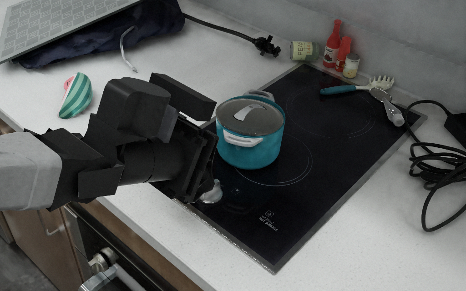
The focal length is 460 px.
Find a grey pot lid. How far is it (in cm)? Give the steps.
Pixel: (240, 117)
Opposite edges: (215, 112), (283, 122)
Apparent size = sqrt((283 - 215)**2 + (122 - 112)**2) = 69 px
Real size ~ 11.2 cm
Depth = focal length * real size / apparent size = 460 * 11.2 / 69 = 74.7 cm
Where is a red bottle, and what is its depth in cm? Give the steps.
Pixel: (331, 57)
Opposite edges: (327, 67), (339, 19)
Apparent size = sqrt((339 - 327)**2 + (67 - 19)**2) = 49 px
Real size ~ 11.0 cm
Depth = focal length * real size / apparent size = 460 * 11.0 / 49 = 103.3 cm
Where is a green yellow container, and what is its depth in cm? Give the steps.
Pixel: (312, 52)
Opposite edges: (289, 50), (319, 50)
Apparent size = 319 - 289 = 30 px
Real size ~ 6.9 cm
Depth = focal length * real size / apparent size = 460 * 6.9 / 30 = 105.8 cm
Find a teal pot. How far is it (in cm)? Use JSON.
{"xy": [245, 151], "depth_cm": 73.7}
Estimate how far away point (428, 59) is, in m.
0.910
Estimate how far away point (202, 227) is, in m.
0.687
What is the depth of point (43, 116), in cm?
87.5
